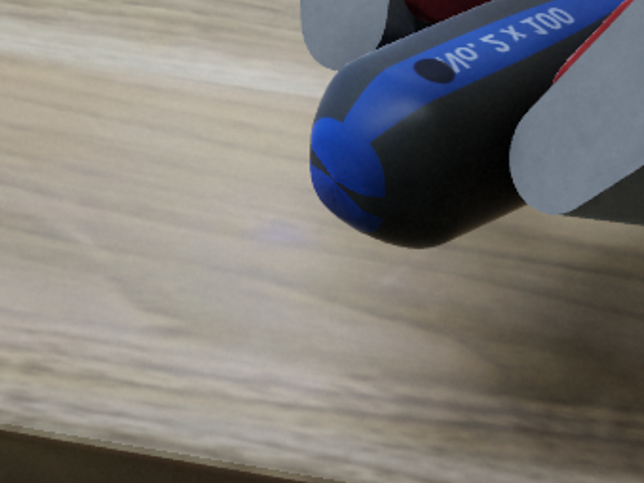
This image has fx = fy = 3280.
<question>closest to cam between the surface at (240,12) and the surface at (612,113)? Format: JSON</question>
<answer>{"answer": "surface at (612,113)"}</answer>
<question>Tell me the distance from the viewpoint to the surface at (44,464). In metres, please. Format: JSON</question>
<answer>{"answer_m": 0.582}</answer>
<question>Check whether the distance from the camera to the surface at (86,231) is below 0.41 m. Format: JSON</question>
<answer>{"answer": false}</answer>
<question>camera to the surface at (587,33) longer than camera to the surface at (242,63)? Format: JSON</question>
<answer>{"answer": false}</answer>
<question>Length of the straight line joining the surface at (242,63) and the surface at (612,113) (metres)? Format: JSON</question>
<answer>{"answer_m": 0.156}</answer>
<question>The surface at (629,284) — depth (metres)? Format: JSON</question>
<answer>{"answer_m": 0.608}</answer>
